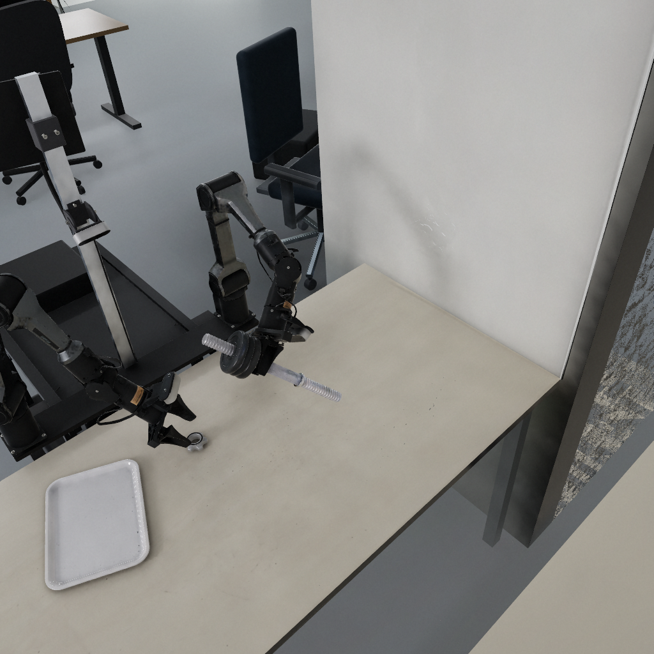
Measured point to point, the office chair at (260,127) and pixel (507,65) are 6.4ft apart.
Measured point to point, the black plate at (231,363) and pixel (444,109) are 2.5ft apart.
Measured point to point, the silver dumbbell bar at (298,380) and the white tray at (83,506) are 1.7ft apart.
